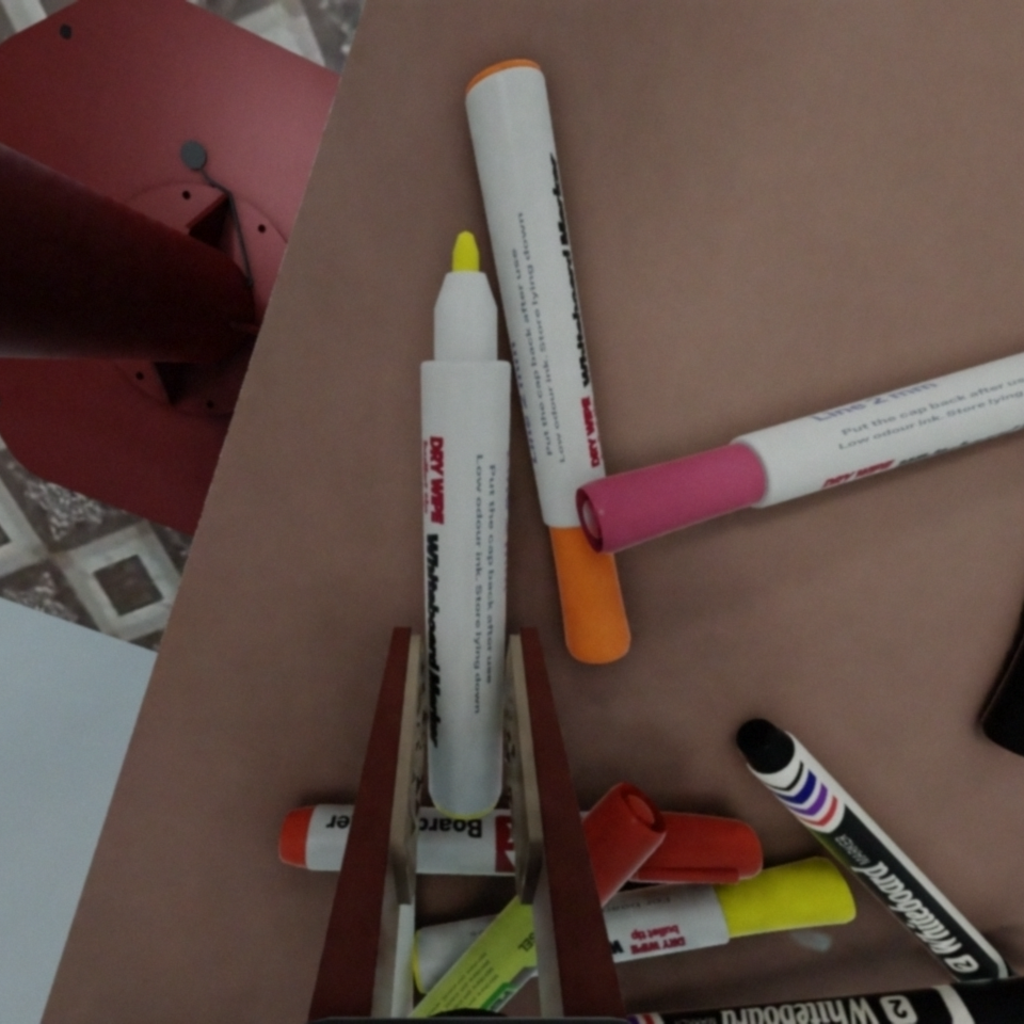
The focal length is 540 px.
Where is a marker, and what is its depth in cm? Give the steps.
Pixel: (555, 376)
Edges: (500, 63), (572, 526)
Apparent size = sqrt((572 - 500)^2 + (526 - 63)^2) = 469 px
Real size ≈ 9.2 cm
Distance = focal length * real size / apparent size = 540 * 9.2 / 469 = 10.6 cm
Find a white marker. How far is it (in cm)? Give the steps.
Pixel: (480, 482)
Edges: (466, 231), (466, 818)
Apparent size = 818 - 231 = 587 px
Real size ≈ 11.3 cm
Distance = focal length * real size / apparent size = 540 * 11.3 / 587 = 10.4 cm
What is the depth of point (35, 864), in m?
0.614
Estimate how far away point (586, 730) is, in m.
0.157
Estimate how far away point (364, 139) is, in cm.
11.8
